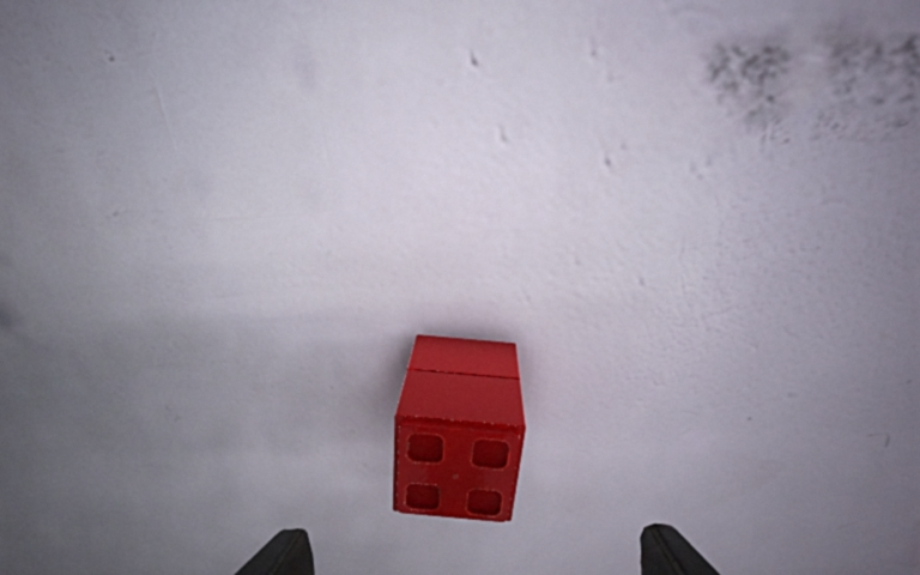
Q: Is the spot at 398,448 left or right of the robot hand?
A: I'd say left.
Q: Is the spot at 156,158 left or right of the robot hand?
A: I'd say left.
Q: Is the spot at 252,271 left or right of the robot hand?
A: I'd say left.
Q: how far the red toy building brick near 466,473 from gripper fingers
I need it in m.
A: 0.025 m from the fingertips.
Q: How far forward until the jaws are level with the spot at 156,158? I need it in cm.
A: About 6.8 cm along the axis.
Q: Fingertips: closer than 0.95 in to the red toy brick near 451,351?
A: no
